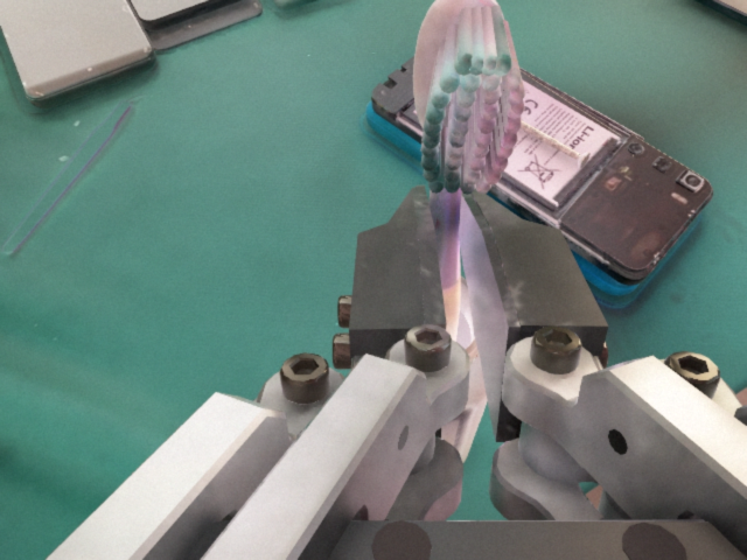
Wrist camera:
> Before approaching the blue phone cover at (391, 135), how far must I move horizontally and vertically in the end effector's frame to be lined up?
Left by 9 millimetres, down by 52 millimetres.
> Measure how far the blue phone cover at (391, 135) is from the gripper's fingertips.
203 millimetres.
